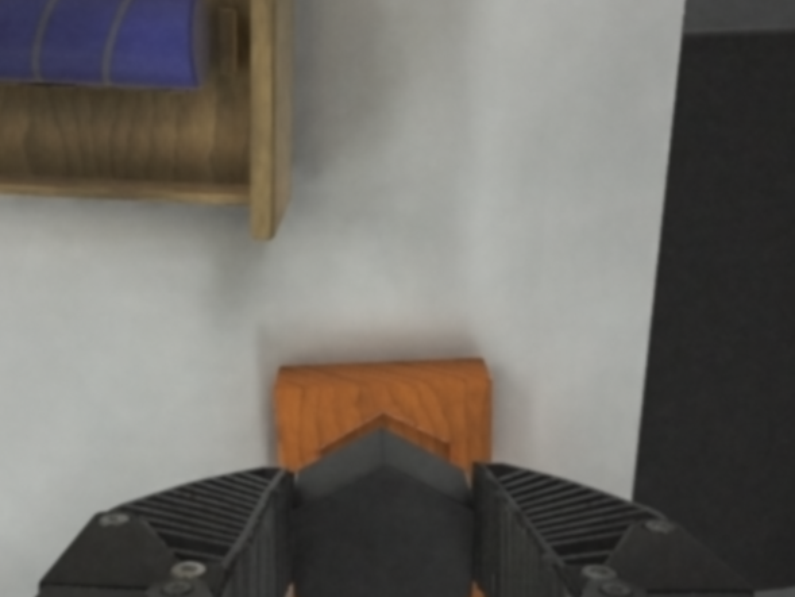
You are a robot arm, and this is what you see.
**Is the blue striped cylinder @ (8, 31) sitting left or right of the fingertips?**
left

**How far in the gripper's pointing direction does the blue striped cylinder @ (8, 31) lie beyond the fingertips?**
about 0.011 metres

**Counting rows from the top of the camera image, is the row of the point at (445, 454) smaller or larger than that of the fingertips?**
smaller

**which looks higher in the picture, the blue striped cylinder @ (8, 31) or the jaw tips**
the blue striped cylinder @ (8, 31)

